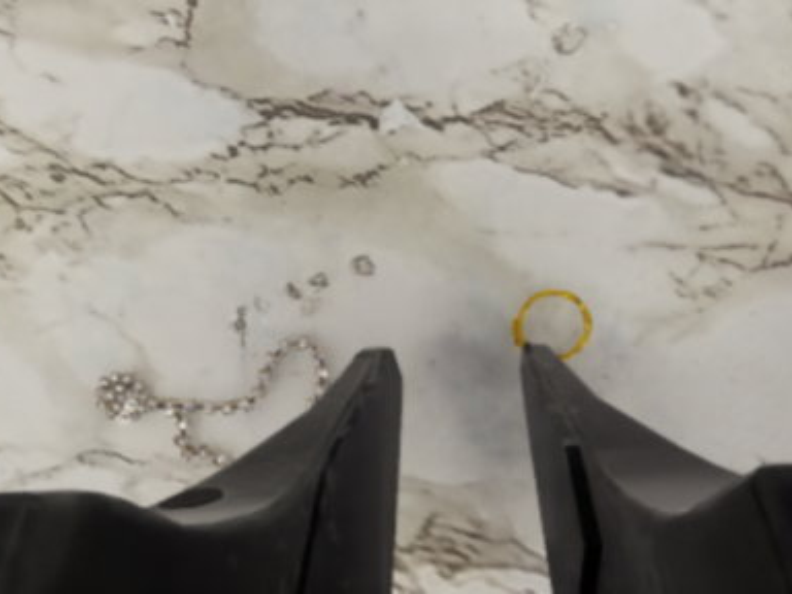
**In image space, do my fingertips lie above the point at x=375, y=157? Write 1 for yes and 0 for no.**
0

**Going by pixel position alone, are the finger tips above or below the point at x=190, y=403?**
above

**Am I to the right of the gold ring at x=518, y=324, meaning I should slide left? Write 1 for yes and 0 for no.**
0

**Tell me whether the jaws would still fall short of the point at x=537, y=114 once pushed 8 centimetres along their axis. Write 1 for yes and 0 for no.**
0

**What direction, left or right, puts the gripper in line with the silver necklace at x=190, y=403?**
left

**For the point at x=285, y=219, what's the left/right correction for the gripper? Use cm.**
left 4

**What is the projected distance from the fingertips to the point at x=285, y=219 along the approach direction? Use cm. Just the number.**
4

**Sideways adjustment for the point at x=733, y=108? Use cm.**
right 6

